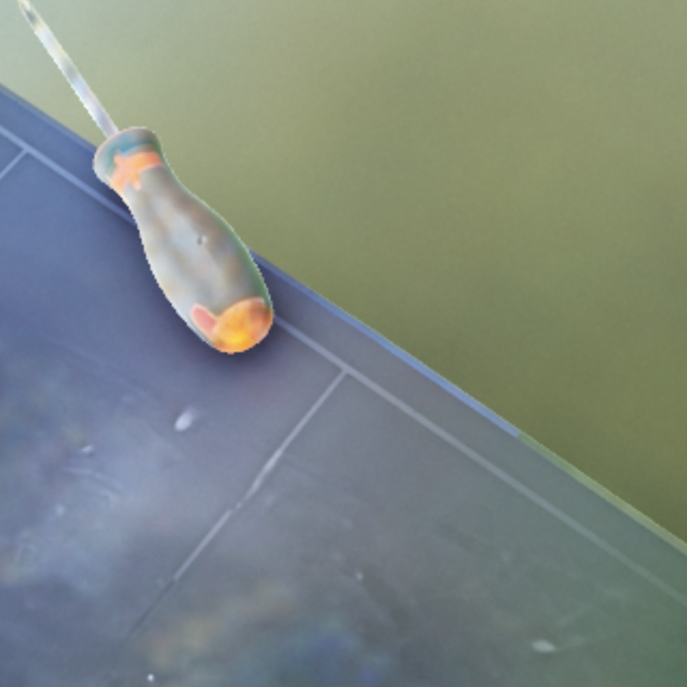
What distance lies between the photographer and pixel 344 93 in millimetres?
1507

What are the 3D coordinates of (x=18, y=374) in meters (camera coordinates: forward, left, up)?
(0.600, 0.133, -0.013)

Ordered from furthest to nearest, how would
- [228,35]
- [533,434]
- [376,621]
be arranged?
[228,35] > [533,434] > [376,621]

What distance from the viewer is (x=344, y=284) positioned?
1417 mm

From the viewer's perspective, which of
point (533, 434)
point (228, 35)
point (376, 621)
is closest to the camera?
point (376, 621)

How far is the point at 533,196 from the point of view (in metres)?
1.43

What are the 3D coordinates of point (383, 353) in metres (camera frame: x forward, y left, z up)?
(0.585, -0.016, -0.004)

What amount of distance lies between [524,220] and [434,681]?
3.079 feet

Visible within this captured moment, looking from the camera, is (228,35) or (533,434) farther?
(228,35)

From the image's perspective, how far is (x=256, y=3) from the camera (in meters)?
1.57

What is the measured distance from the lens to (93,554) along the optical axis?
56.5 cm

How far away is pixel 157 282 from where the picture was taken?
60.9 centimetres

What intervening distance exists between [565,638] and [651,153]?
3.227 feet

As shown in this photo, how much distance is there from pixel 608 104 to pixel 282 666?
104.1 centimetres

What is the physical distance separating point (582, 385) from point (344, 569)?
829 millimetres

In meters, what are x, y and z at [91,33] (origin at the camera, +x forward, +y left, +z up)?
(1.573, 0.274, 0.338)

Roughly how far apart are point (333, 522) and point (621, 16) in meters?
1.08

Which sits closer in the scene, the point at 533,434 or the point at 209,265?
the point at 209,265

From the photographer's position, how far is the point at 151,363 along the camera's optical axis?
23.41 inches

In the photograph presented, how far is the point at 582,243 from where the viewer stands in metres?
1.41

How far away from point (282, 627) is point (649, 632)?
13.7 centimetres

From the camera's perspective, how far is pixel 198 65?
1.54m
